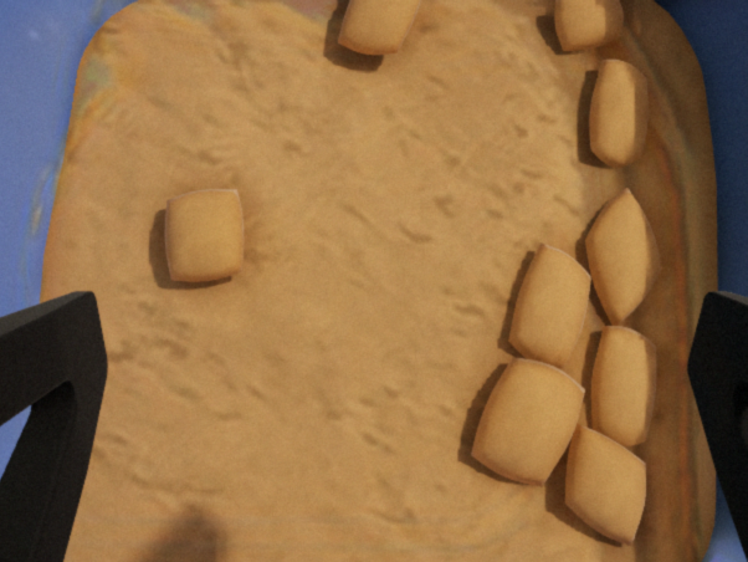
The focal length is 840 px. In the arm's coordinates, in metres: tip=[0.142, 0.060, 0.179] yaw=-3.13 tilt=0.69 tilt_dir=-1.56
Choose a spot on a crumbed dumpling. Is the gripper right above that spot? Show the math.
Crumbed dumpling: at (193, 235)
Where the gripper would land: (371, 377)
Offset right in the image ≈ -0.055 m
Offset up in the image ≈ 0.042 m
Image right, in the arm's axes = (cos(yaw), sin(yaw)) = (cos(-3.13), sin(-3.13)) = (-1.000, -0.012)
Image up, in the arm's axes = (-sin(yaw), cos(yaw)) = (0.012, -1.000)
Move = offset right × image right + offset up × image up = -0.055 × (-1.000, -0.012) + 0.042 × (0.012, -1.000) = (0.056, -0.041) m
New position = tip + move = (0.142, 0.060) + (0.056, -0.041) = (0.198, 0.019) m
Length of the move = √(0.056² + (-0.041)²) = 0.069 m
Lined up (within 0.02 m)? 0.069 ≥ 0.02, so no
